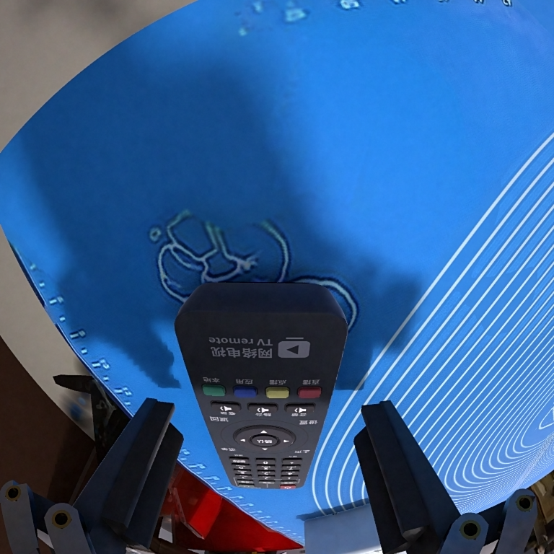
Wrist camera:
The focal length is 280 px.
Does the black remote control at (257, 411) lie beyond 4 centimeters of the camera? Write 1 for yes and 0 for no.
1
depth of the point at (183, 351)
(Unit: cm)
about 7.7 centimeters
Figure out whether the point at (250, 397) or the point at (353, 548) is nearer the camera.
the point at (250, 397)
